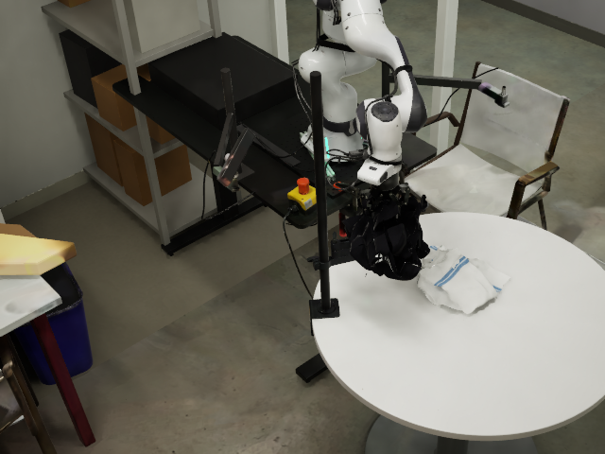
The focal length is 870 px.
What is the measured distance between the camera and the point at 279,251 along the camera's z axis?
12.515 ft

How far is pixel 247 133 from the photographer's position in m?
2.409

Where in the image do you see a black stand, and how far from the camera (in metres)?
[315, 106], 2.082 metres

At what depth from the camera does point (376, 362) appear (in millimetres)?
2355

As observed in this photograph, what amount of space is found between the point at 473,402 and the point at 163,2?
191.5 centimetres

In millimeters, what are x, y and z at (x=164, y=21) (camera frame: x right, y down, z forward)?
(-528, -784, 3303)

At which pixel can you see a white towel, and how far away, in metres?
(479, 279), 2.531 metres

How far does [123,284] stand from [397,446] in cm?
139.8

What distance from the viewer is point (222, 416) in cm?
311.8

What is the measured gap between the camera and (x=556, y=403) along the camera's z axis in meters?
2.218

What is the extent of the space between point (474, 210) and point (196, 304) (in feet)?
3.900

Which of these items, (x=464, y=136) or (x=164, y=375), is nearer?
(x=164, y=375)

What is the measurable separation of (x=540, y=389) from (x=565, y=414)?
97 mm

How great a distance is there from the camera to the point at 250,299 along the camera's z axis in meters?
3.584

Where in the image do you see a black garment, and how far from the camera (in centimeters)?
(392, 255), 225.5 centimeters

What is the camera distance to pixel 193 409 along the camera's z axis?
315.0 cm

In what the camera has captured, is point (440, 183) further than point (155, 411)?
Yes

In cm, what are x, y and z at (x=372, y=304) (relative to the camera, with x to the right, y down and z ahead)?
(20.6, 22.5, 253.2)

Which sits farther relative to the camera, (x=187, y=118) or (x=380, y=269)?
(x=187, y=118)

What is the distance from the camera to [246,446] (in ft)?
9.878
